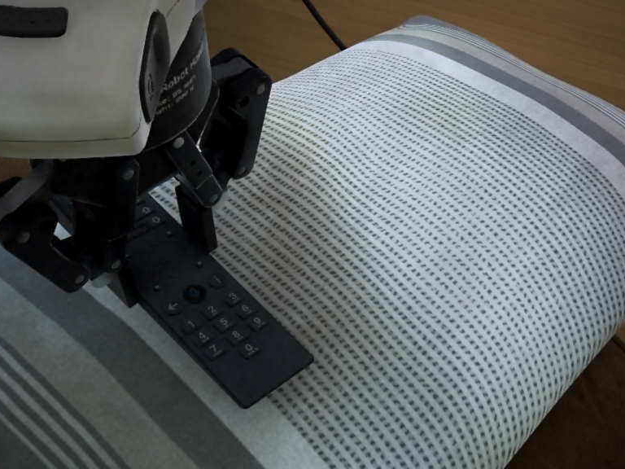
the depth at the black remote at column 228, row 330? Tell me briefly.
Maybe 42 centimetres.
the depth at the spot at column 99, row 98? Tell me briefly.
Maybe 24 centimetres.
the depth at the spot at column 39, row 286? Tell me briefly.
Maybe 49 centimetres.
